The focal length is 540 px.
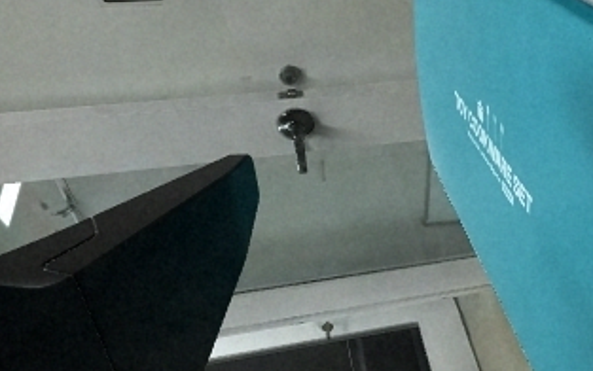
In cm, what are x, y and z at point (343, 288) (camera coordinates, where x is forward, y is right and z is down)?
(187.8, 18.3, 35.0)

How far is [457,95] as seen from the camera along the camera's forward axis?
0.238 meters

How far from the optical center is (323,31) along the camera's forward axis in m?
1.466

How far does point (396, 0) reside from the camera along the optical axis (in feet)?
4.644

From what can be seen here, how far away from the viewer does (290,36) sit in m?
1.476

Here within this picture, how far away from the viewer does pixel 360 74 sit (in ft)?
5.067

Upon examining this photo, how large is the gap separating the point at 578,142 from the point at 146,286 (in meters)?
0.104

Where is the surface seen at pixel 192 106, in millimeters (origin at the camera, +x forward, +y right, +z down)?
(1334, -211, -181)

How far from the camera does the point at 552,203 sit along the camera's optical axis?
5.93 inches

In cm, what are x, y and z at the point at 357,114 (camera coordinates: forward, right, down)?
(135.7, 16.5, -17.9)

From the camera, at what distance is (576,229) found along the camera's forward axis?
136 mm

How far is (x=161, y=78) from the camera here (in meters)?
1.544

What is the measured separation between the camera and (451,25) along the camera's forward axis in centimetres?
22.5

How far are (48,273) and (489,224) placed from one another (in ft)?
0.638
